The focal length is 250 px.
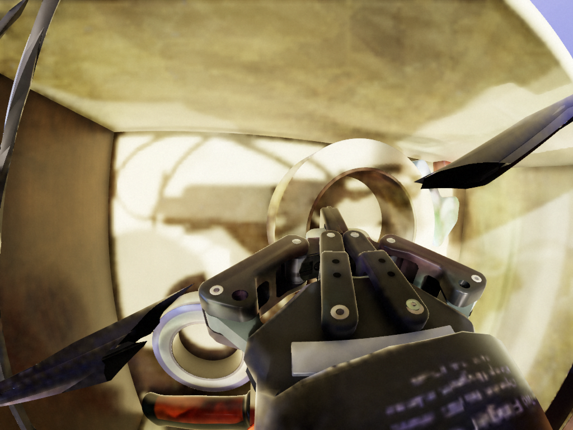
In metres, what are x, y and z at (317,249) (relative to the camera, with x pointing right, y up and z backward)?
(0.015, -0.017, -0.122)

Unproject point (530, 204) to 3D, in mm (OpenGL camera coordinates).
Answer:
(206, 9, -137)

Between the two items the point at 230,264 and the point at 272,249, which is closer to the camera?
the point at 272,249

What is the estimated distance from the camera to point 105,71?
0.066 metres

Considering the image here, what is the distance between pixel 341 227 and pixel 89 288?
0.172m

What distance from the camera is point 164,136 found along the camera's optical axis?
16.2 centimetres

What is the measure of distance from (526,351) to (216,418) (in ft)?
0.876

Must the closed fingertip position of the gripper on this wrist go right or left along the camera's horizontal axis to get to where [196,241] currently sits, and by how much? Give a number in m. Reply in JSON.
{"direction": "left", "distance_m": 0.094}

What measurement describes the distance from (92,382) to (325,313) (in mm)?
67

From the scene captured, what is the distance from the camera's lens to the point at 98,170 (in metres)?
0.138

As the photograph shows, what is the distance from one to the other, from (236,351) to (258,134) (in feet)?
0.568

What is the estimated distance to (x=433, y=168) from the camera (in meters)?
0.202

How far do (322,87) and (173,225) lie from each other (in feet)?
0.456

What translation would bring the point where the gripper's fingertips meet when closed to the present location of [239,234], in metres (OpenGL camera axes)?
(-0.063, -0.011, -0.008)

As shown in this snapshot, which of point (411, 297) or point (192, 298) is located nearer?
point (411, 297)

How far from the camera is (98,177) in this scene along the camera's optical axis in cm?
14.0

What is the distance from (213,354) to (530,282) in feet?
0.912

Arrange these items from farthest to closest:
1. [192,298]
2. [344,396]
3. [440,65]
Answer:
[192,298]
[440,65]
[344,396]

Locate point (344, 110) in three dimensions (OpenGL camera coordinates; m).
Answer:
(0.029, 0.051, -0.112)

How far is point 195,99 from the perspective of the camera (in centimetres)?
10.5

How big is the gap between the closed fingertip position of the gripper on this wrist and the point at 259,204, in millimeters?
50

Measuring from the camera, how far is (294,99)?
105 mm

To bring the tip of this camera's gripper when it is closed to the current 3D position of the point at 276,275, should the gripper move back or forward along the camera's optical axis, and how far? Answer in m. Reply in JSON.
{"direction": "back", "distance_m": 0.049}

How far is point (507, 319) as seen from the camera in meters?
0.146

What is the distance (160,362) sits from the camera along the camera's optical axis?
149 millimetres

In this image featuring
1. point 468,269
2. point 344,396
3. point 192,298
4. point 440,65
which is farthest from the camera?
point 192,298

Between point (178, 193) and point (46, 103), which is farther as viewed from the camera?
point (178, 193)
